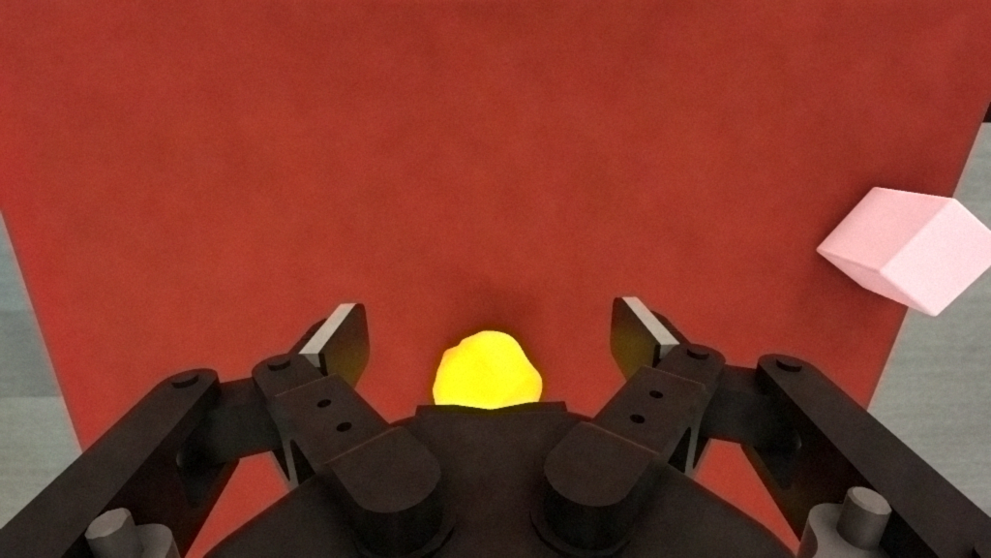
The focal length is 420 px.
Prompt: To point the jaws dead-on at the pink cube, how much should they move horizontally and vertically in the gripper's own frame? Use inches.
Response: 9.1 in right and 0.1 in up

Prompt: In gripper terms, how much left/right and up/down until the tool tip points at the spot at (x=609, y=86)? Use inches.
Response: 2.8 in right and 3.5 in up

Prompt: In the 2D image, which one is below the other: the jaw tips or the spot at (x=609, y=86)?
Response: The jaw tips

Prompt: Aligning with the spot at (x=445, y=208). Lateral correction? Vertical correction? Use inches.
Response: 1.0 in left and 0.8 in up

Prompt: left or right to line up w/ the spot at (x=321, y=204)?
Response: Left

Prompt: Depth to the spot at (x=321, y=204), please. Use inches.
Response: ~10.3 in

